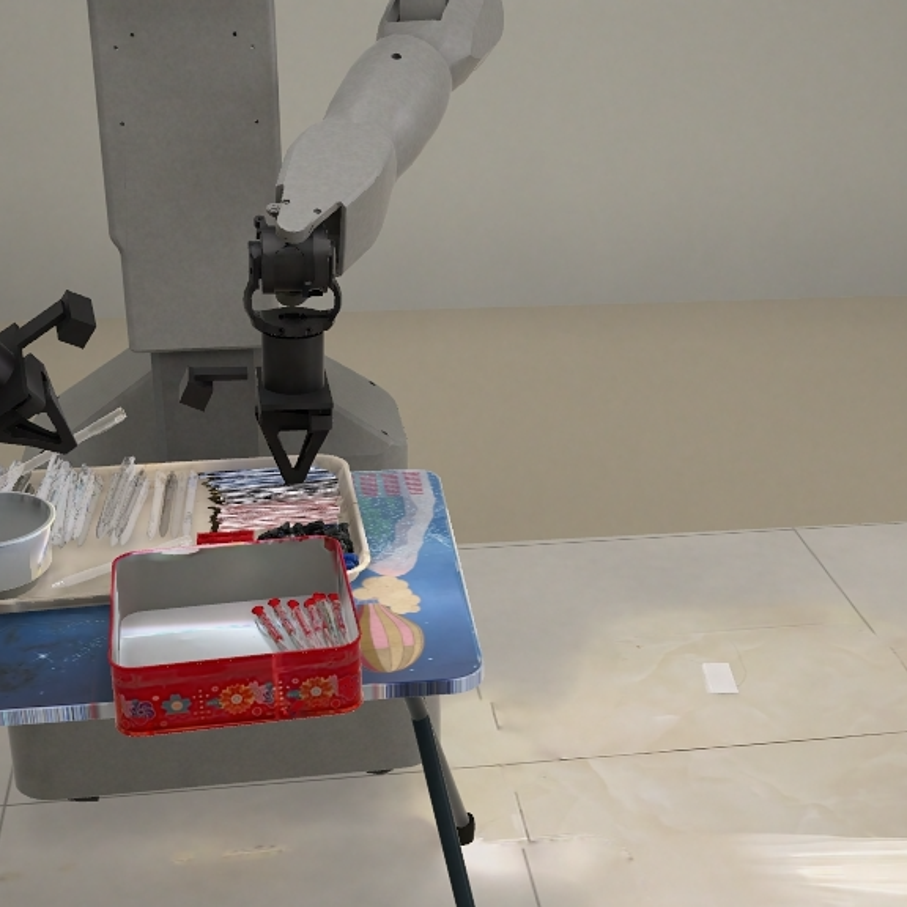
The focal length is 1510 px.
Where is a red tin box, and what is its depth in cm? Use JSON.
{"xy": [180, 613], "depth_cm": 129.6}
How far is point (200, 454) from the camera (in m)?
1.730
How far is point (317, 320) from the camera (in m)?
1.380
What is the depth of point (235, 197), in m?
1.605
